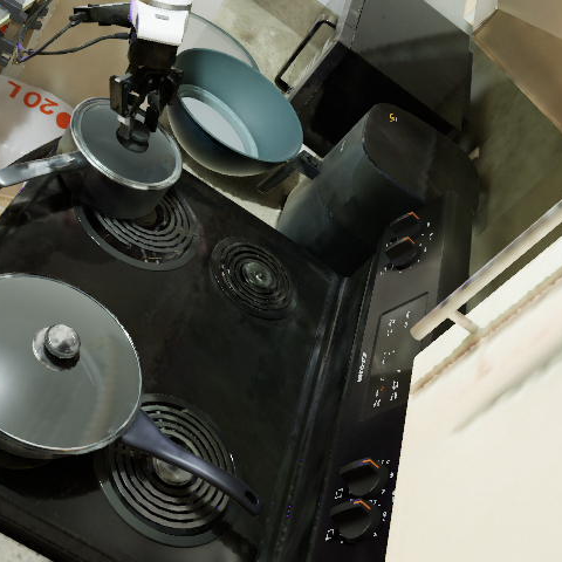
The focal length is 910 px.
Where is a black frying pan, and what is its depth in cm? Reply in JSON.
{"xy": [152, 444], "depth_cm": 116.4}
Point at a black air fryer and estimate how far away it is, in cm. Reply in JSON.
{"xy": [348, 207], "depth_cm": 163.4}
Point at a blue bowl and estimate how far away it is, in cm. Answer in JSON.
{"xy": [273, 108], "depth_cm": 188.2}
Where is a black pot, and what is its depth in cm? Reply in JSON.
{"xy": [75, 170], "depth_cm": 136.7}
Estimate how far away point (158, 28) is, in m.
1.263
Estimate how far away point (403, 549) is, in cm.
62.0
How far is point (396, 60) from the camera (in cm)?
191.4
